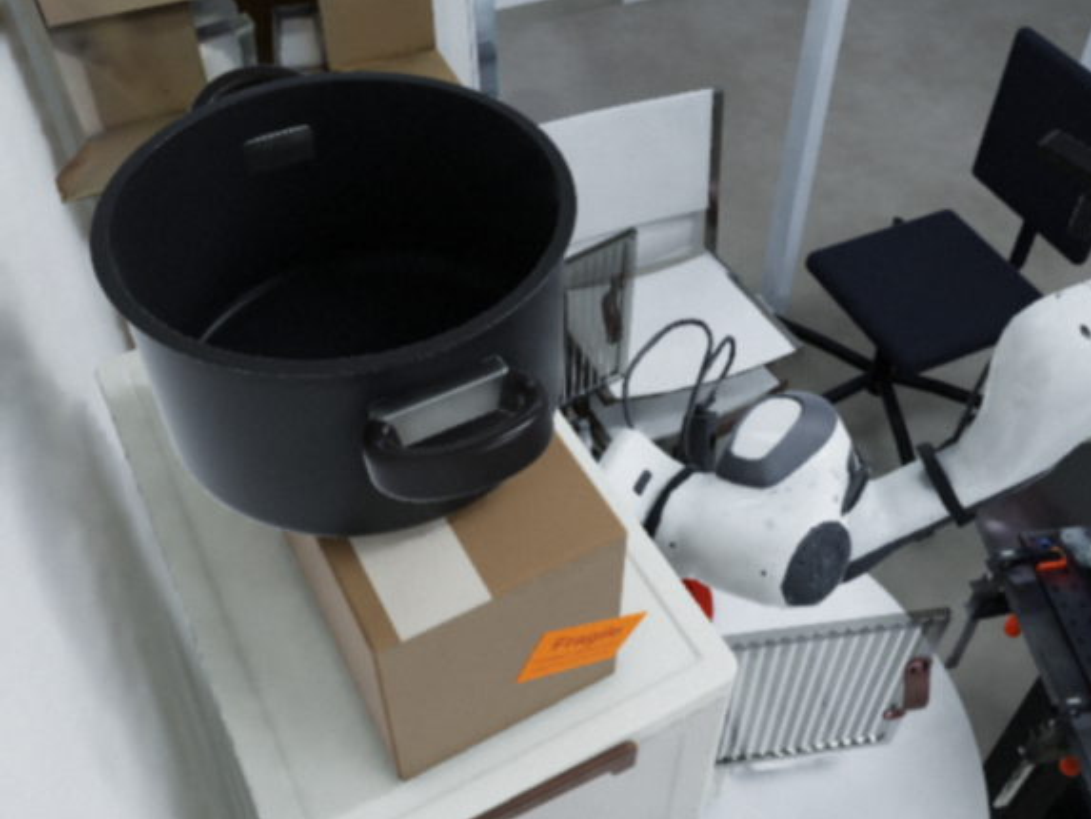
Q1. hey which is further back, the black cooking pot or the office chair located at 909,275
A1. office chair

Q2. How much is the width of the black cooking pot? In feet, please. Just the number.
A2. 0.7

